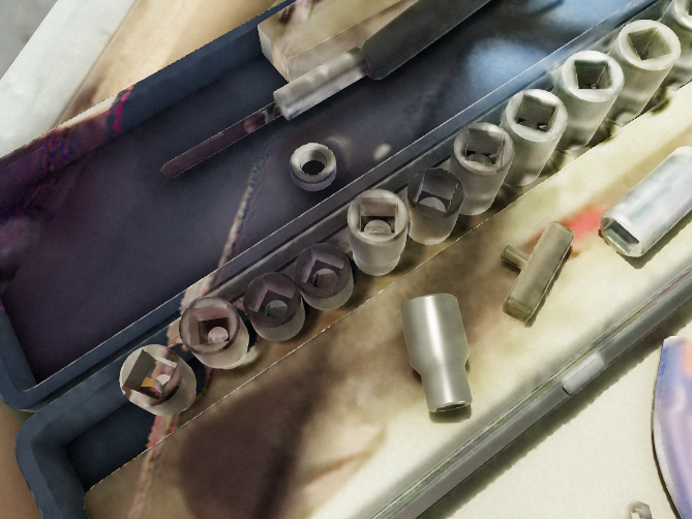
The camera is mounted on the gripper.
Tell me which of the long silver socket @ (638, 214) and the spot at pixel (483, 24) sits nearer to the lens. long silver socket @ (638, 214)
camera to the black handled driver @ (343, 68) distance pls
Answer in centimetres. 29
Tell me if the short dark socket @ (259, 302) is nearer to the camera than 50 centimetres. Yes.
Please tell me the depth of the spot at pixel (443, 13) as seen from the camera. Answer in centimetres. 30
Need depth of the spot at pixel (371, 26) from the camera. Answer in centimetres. 30
